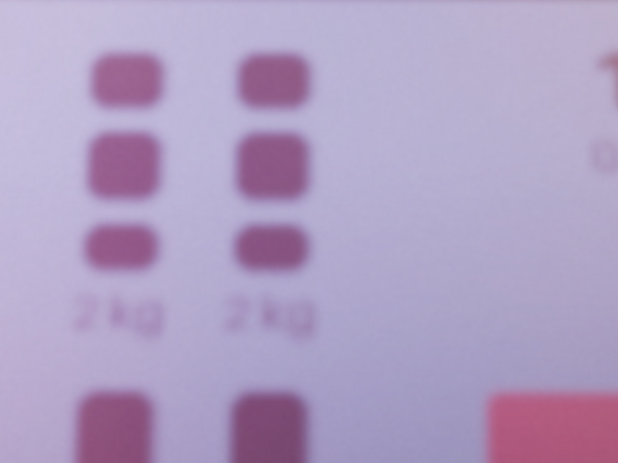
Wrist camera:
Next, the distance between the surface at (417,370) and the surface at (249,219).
0.019 meters.
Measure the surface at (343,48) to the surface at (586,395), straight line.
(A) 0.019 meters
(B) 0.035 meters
(B)
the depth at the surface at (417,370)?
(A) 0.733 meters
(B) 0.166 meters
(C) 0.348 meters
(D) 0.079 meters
(B)
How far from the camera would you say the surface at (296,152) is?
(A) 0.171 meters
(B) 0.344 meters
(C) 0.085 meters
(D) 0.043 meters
(A)
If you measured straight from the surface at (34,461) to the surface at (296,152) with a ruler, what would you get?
0.033 meters.
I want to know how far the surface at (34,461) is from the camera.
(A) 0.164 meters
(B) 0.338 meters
(A)
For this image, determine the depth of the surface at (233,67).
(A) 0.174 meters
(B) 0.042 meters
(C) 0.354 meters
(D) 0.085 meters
(A)
